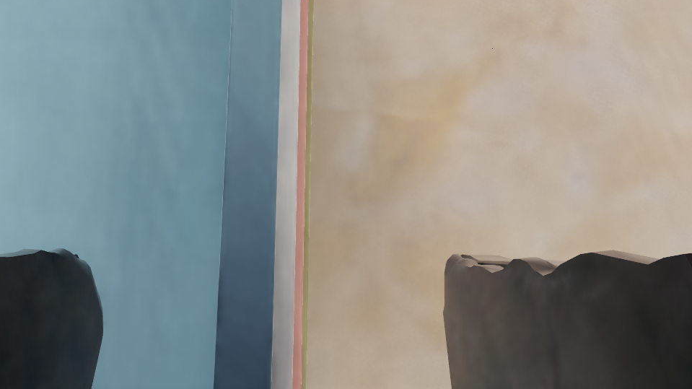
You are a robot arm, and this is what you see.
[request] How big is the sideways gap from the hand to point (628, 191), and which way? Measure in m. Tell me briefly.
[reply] Looks like 0.121 metres to the right.
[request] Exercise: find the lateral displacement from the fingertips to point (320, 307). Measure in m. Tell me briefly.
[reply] 0.006 metres to the right to line up with point (320, 307).
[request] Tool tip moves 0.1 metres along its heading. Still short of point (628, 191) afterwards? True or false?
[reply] true
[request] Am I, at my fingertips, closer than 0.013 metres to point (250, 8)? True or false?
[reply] false
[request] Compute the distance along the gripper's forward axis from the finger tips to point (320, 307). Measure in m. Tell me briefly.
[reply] 0.133 metres more.
